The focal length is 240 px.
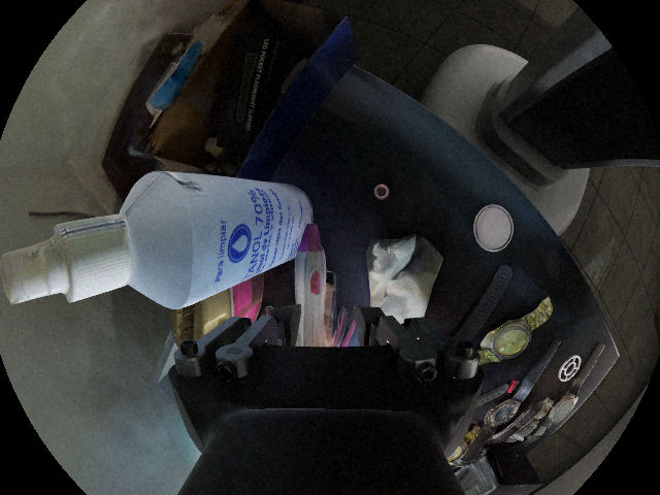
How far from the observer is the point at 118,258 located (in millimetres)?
65

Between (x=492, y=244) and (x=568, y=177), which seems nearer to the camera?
(x=492, y=244)

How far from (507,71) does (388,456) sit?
2.532 feet

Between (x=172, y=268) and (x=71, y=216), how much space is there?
664mm

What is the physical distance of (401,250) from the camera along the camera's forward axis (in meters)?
0.204

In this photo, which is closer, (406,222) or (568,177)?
(406,222)

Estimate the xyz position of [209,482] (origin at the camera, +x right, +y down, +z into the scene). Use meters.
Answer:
(-0.014, 0.028, 0.016)

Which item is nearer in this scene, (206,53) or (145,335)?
(206,53)

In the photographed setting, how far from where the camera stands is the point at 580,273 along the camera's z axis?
0.163 m

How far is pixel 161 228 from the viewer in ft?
0.261

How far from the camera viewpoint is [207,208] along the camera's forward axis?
0.095 metres

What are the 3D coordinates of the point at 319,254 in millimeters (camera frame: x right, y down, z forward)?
(-9, 6, 206)

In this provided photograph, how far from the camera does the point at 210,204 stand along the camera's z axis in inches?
3.81

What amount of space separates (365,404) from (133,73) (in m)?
0.998

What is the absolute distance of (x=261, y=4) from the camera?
24.7 cm

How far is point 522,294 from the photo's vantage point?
18.6 cm

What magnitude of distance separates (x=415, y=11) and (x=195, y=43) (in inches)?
38.71
